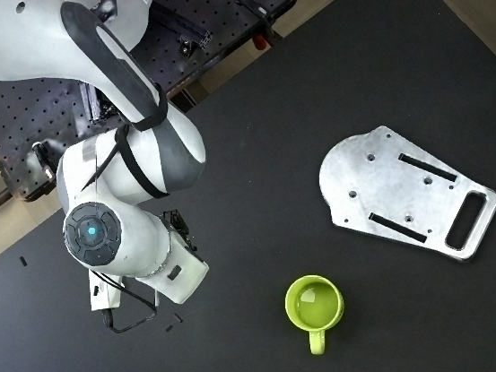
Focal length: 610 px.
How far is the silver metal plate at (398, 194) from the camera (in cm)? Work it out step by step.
Real size: about 28.3 cm
Opposite edges: (324, 158), (482, 237)
Size in the image = sqrt((482 - 324)^2 + (237 - 158)^2) = 177 px
Distance = focal length * real size / size in the image = 610 * 28.3 / 177 = 97.5 cm
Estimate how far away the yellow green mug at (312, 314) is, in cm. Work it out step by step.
Real size: about 8.4 cm
Opposite edges: (296, 325), (341, 295)
Size in the image = sqrt((341 - 296)^2 + (325 - 295)^2) = 54 px
Distance = focal length * real size / size in the image = 610 * 8.4 / 54 = 94.9 cm
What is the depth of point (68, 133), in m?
1.209
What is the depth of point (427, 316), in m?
0.985
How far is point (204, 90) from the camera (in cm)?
200.4
